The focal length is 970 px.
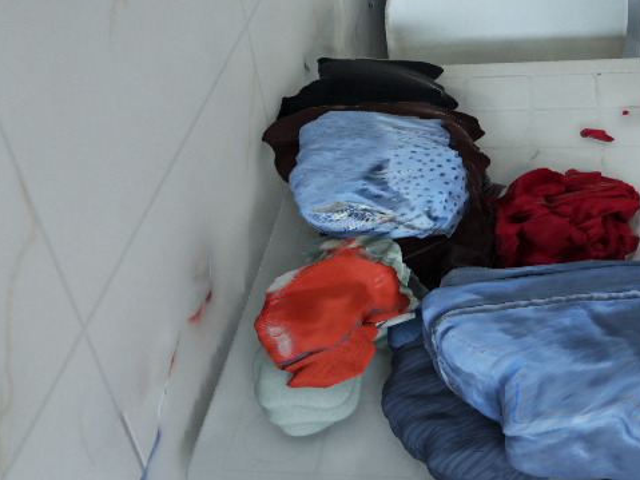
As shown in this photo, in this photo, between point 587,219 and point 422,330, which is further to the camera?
point 587,219

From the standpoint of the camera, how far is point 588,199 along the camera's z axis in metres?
1.138

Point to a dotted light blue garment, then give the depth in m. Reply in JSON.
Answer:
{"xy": [416, 186], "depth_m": 1.050}

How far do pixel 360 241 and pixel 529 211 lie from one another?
0.236 meters

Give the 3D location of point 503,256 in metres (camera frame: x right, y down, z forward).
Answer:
(0.209, 0.018, 1.098)

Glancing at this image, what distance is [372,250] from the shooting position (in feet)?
3.299

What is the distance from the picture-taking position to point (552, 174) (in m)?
1.182

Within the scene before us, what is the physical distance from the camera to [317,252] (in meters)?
1.068

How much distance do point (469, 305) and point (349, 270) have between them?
152 millimetres

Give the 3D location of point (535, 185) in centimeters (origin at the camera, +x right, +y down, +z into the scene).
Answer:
(26.5, -6.7, 118.2)

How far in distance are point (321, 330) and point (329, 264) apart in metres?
0.080

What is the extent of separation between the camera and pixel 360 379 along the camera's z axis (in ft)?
3.162

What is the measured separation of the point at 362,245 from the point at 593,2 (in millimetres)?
855

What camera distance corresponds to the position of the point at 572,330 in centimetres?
82.5

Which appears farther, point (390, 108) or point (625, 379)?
point (390, 108)

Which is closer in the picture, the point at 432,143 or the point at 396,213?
the point at 396,213

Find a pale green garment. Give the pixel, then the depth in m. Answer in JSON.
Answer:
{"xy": [310, 409], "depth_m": 0.924}

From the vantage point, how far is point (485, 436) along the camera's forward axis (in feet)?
2.795

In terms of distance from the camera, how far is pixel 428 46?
1.696 m

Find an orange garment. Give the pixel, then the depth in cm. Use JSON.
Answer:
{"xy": [342, 312], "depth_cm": 95.5}
